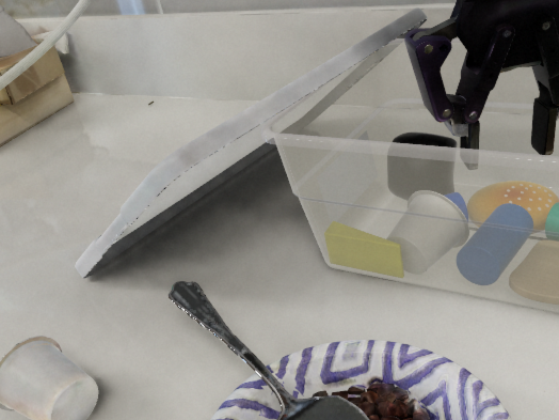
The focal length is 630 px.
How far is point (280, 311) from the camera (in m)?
0.439
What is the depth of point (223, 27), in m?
0.775
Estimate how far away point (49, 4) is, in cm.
92.6
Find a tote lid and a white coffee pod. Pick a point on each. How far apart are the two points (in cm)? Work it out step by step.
Tote lid: at (214, 148), depth: about 37.5 cm
White coffee pod: at (28, 376), depth: about 36.1 cm
Difference across the image: about 17.0 cm
Depth difference = 37.5 - 36.1 = 1.4 cm
Distance = sqrt(difference across the image^2 + depth difference^2) = sqrt(17.0^2 + 1.4^2) = 17.1 cm
